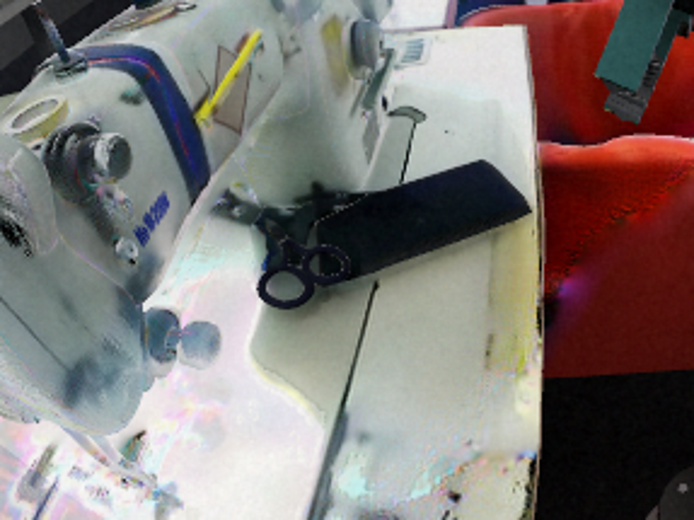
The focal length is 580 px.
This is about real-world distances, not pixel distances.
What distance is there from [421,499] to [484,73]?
499 millimetres

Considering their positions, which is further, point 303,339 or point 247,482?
point 303,339

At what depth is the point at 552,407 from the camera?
114.1 cm

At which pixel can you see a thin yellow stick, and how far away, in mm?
[233,73], 308 mm

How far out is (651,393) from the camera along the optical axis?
1.10 meters

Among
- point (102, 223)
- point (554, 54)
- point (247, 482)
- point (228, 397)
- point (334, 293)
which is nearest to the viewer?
point (102, 223)

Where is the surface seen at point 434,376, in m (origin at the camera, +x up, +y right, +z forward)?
(-0.076, 0.056, 0.369)

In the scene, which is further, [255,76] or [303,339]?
[303,339]

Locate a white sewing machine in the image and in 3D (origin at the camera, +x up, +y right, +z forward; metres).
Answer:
[47, 274], at (-0.007, -0.114, 0.200)

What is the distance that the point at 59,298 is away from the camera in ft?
0.67

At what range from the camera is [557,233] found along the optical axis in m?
0.61

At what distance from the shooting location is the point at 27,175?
166mm

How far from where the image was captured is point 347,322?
16.45 inches

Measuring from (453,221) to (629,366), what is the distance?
468 mm

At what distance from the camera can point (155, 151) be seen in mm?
259

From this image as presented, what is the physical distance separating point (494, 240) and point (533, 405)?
0.15 meters

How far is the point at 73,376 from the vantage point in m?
0.21

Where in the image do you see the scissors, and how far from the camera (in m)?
[337,252], 0.450 m

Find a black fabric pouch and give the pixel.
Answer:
(395, 223)

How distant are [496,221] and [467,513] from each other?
0.24 meters

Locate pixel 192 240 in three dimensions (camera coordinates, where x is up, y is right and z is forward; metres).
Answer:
(0.017, -0.145, 0.528)
